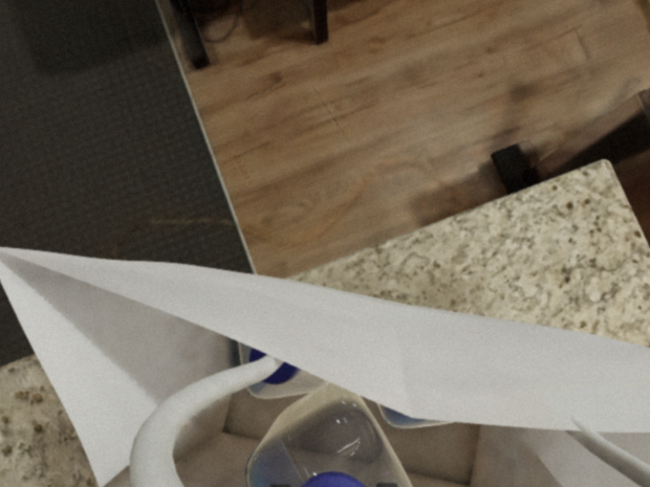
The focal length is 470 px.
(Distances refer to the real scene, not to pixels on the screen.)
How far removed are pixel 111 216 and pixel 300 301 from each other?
4.255ft

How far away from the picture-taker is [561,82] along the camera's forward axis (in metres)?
1.350

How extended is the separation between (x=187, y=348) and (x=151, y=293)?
0.108 meters

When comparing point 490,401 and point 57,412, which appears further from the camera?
point 57,412

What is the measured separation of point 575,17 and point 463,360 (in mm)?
1561

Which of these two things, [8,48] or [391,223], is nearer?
[391,223]

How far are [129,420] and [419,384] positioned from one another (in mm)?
86

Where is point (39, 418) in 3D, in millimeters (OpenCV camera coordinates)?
(-198, 121, 323)

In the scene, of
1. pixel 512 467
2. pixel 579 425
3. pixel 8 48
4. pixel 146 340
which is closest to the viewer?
pixel 579 425

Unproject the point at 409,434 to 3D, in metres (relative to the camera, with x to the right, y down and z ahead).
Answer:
(0.077, 0.173, 0.420)

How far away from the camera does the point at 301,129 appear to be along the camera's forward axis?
135.9cm

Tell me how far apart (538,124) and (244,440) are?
1261mm

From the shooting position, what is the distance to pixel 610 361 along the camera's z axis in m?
0.170

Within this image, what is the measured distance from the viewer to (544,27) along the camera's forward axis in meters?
1.373

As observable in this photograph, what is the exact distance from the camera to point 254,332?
12.5 centimetres

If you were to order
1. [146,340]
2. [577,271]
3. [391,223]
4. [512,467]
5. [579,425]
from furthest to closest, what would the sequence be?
[391,223]
[577,271]
[512,467]
[146,340]
[579,425]

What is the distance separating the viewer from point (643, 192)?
4.269 feet

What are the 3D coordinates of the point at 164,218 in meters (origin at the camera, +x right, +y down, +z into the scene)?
(-0.459, -0.072, 1.338)

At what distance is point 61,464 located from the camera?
0.319m

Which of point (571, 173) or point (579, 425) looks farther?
point (571, 173)

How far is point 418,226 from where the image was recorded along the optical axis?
131.0 cm

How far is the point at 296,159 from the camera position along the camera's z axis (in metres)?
1.347

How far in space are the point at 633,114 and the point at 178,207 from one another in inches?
43.18
